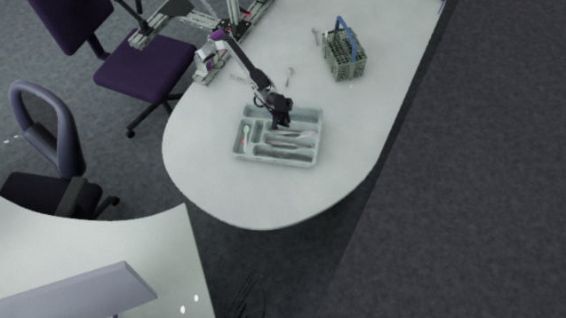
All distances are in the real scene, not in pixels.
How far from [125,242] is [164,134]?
0.500 m

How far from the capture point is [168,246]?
57.18 inches

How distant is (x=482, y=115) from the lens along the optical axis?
2614 millimetres

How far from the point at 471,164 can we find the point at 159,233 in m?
1.930

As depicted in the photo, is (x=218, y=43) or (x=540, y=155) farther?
(x=540, y=155)

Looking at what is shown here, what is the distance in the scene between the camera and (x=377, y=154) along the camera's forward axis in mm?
1628

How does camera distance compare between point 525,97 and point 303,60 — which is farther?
point 525,97

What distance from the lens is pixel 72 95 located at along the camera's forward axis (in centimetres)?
280.5

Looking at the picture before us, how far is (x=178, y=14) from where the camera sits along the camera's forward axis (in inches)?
80.35

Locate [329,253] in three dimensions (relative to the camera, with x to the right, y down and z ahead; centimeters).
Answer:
(26.0, 53.4, 216.8)

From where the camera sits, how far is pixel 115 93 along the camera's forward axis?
2802 millimetres

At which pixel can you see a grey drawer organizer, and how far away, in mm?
(308, 123), 1646 mm

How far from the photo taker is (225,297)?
6.779 ft

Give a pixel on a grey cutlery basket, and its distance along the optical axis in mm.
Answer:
(343, 49), 1810 mm

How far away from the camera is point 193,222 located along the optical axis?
2.285 m

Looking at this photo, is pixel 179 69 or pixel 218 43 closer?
pixel 218 43

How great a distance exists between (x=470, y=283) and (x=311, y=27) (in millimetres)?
1609

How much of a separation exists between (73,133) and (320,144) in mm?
1013

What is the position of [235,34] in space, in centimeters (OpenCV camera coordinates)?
(-24.3, -63.0, 194.0)
